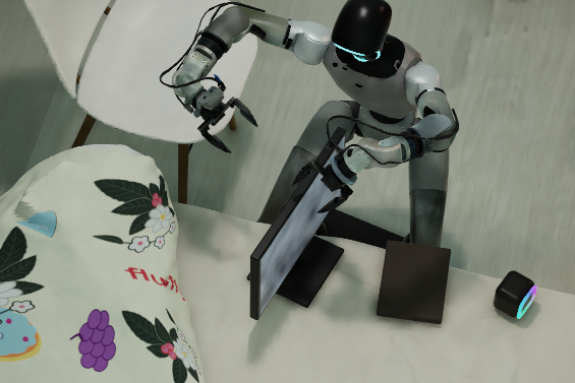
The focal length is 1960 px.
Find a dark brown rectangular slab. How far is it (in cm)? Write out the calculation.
Pixel: (417, 292)
Edge pixels: (381, 277), (446, 286)
Size in the image = sqrt((446 - 381)^2 + (286 - 277)^2) = 66 px
True size ≈ 15.0 cm
Distance from the camera = focal length * true size / size in the image = 1960 * 15.0 / 66 = 445.5 cm
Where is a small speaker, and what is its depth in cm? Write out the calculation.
Pixel: (522, 292)
Edge pixels: (504, 312), (525, 276)
Size in the image = sqrt((525 - 504)^2 + (312 - 276)^2) = 42 px
True size ≈ 9.6 cm
Distance from the camera = focal length * true size / size in the image = 1960 * 9.6 / 42 = 448.0 cm
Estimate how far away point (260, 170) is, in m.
5.202
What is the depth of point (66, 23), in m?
4.781
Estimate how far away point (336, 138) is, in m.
4.343
